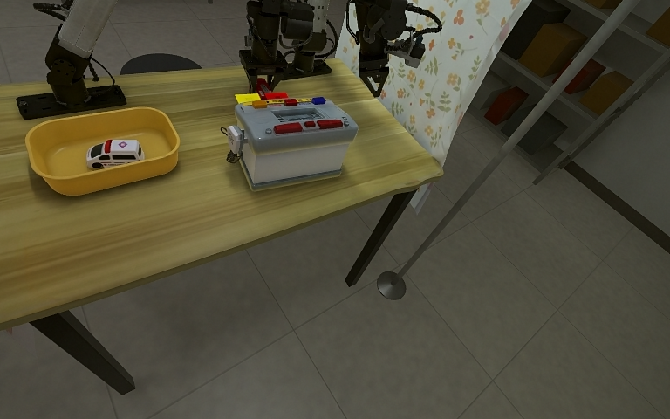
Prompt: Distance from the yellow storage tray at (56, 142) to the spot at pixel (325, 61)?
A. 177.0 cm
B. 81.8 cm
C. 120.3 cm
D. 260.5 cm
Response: B. 81.8 cm

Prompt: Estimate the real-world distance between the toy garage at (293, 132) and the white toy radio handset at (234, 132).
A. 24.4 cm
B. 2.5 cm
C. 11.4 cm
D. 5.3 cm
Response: C. 11.4 cm

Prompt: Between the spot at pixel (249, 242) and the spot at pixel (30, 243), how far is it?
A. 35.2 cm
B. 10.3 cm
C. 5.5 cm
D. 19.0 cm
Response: A. 35.2 cm

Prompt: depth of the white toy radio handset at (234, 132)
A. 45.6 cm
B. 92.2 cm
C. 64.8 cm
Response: C. 64.8 cm

